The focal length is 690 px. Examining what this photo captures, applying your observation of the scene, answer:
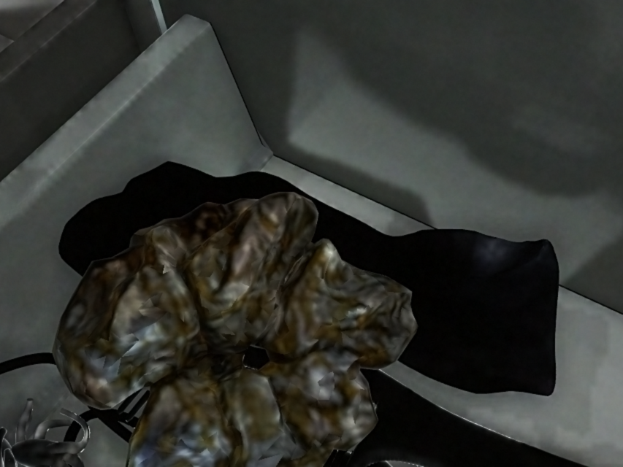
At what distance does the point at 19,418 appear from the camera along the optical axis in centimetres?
25.6

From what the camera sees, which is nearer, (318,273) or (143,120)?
(318,273)

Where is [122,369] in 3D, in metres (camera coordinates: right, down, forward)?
(-0.059, 0.042, 0.217)

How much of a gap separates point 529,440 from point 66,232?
0.591 feet

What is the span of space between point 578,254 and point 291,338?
0.382ft

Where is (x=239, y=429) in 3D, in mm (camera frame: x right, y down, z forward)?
(-21, 58, 206)

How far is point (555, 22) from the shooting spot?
191 millimetres

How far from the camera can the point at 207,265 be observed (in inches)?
8.41

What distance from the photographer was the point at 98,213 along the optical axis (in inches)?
10.00

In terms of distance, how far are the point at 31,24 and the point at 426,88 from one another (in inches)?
9.30

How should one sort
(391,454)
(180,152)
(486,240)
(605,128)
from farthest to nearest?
(180,152) → (486,240) → (391,454) → (605,128)

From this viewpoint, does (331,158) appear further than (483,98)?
Yes

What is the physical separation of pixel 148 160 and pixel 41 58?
0.060m

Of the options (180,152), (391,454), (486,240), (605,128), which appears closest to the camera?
(605,128)

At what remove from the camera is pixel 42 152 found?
9.62 inches

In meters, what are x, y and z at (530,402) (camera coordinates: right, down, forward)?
(0.080, 0.062, 0.251)

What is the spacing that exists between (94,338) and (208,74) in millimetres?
124

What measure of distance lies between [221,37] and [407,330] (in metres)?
0.142

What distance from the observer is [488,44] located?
8.24 inches

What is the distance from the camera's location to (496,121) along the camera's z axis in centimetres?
23.1

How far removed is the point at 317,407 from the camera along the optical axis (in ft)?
0.710

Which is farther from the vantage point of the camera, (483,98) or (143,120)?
(143,120)

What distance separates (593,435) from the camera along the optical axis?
24.3 centimetres
